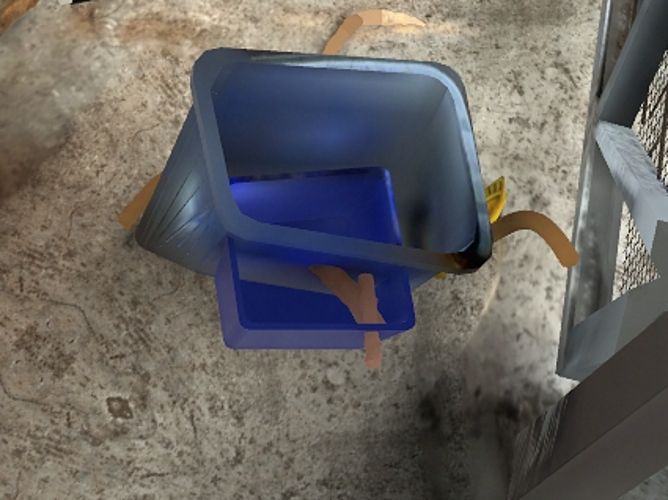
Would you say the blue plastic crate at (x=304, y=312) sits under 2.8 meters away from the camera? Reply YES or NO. NO
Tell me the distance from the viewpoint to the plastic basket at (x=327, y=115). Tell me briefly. 3.87 meters.
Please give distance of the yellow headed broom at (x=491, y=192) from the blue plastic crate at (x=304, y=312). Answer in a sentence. It's about 0.35 meters.
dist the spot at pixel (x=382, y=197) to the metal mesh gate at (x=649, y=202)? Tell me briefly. About 0.42 meters, straight-line.
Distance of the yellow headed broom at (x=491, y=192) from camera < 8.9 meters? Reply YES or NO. YES
